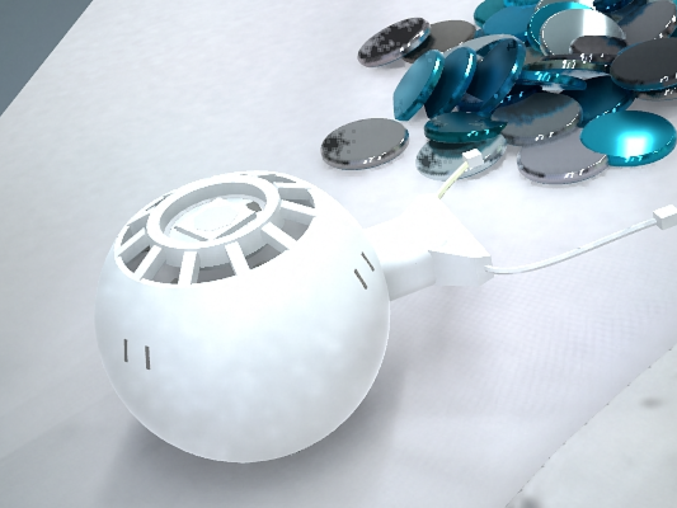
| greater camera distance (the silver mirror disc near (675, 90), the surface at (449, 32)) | surface at (449, 32) |
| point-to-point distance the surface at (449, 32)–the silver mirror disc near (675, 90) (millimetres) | 97 |
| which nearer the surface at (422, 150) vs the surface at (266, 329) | surface at (266, 329) |
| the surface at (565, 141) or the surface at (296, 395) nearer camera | surface at (296, 395) |
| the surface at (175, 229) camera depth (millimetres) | 293 |
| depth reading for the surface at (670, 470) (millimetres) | 275 |
